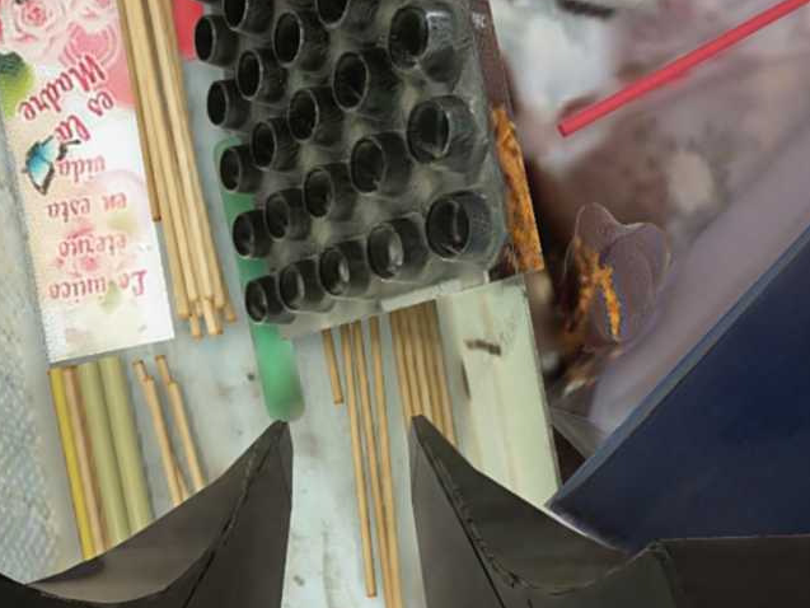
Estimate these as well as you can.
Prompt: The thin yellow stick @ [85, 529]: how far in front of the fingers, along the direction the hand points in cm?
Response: ~2.1 centimeters

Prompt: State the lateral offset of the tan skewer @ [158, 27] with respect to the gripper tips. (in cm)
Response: left: 6.1 centimeters

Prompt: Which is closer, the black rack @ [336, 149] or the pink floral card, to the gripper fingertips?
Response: the black rack

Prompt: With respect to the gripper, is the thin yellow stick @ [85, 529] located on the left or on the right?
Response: left

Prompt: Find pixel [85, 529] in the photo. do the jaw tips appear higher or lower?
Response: higher

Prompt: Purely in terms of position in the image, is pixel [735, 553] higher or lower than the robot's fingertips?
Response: lower

